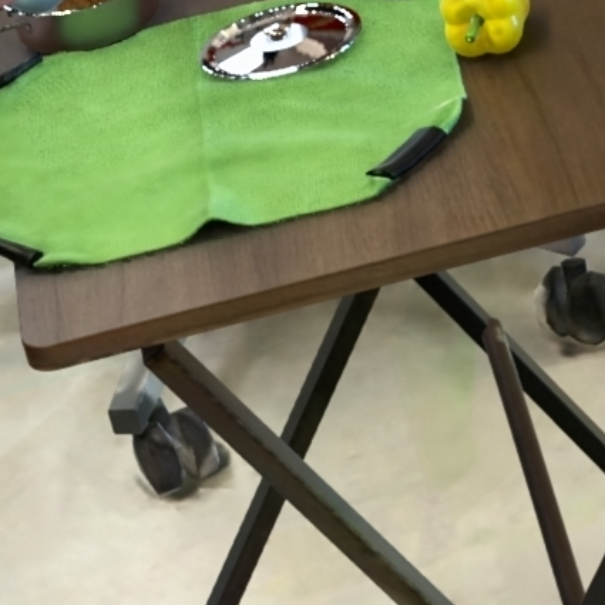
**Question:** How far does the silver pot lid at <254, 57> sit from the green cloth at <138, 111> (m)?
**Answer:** 0.08

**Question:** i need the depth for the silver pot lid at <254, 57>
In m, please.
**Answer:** 2.46

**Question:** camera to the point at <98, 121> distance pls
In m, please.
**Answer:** 2.44

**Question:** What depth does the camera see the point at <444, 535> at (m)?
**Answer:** 3.30

